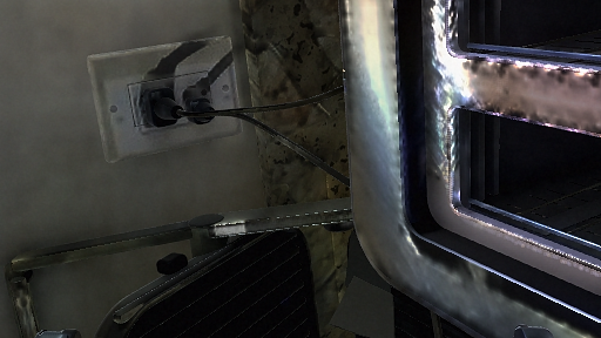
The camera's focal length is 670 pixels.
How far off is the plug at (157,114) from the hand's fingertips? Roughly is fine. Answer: Around 39 centimetres.
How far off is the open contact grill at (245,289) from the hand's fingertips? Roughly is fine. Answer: Around 37 centimetres.
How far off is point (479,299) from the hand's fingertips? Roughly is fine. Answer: Around 11 centimetres.
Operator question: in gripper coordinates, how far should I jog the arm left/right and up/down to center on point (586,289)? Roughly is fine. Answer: Right by 9 centimetres, down by 4 centimetres.
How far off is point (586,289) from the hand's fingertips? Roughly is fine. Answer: Around 11 centimetres.
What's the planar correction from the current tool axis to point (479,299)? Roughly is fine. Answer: Right by 6 centimetres, down by 6 centimetres.
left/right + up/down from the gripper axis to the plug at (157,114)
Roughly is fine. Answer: Left by 11 centimetres, down by 13 centimetres.
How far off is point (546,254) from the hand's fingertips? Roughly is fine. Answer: Around 11 centimetres.
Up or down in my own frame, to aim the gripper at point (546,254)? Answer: Down.
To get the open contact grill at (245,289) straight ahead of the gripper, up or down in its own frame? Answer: Down.
